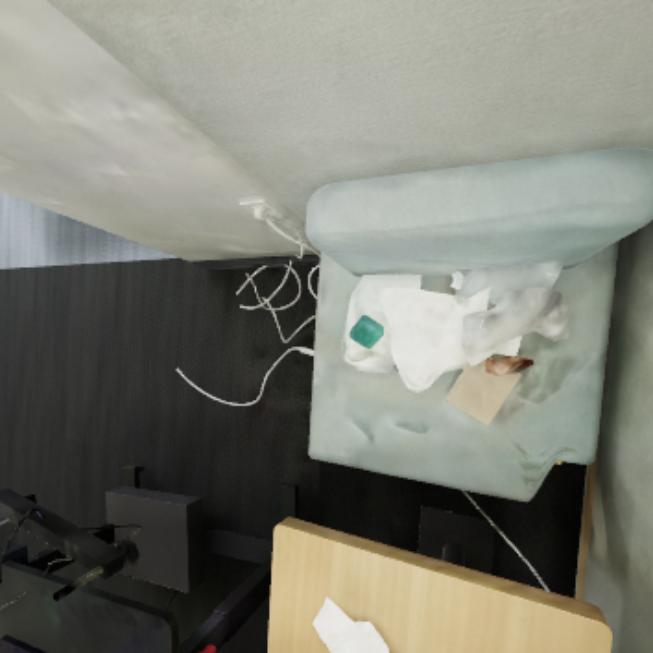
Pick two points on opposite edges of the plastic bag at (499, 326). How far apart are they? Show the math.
Real span ≈ 19.8 cm
Endpoints: (463, 337), (568, 306)
Span in the image = √((568 - 463)² + (337 - 306)²) = 109 px
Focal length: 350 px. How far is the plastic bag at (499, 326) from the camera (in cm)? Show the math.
Distance from the camera = focal length × real span / span in the image = 350 × 19.8 / 109 = 63.6 cm
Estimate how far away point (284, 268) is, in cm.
144.3
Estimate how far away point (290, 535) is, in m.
0.60
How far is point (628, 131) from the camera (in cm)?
42.2
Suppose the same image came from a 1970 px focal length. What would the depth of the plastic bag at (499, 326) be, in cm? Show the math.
Distance from the camera = focal length × real span / span in the image = 1970 × 19.8 / 109 = 357.9 cm
